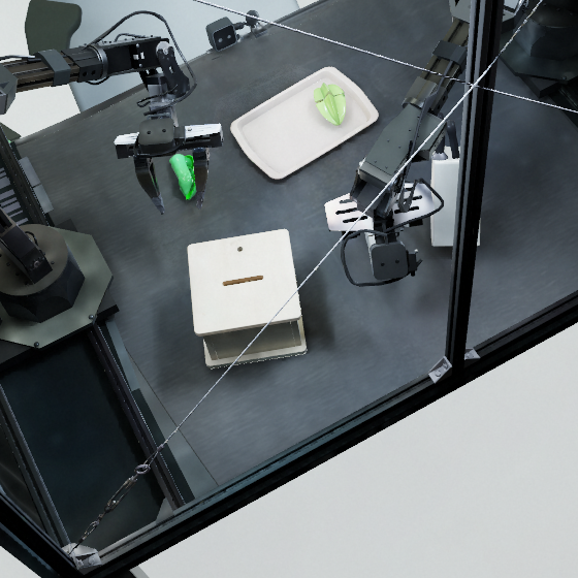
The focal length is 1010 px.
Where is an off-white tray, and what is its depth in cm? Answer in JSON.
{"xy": [292, 140], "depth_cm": 168.6}
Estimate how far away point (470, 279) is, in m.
1.219
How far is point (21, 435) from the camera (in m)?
1.463
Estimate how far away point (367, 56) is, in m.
1.764
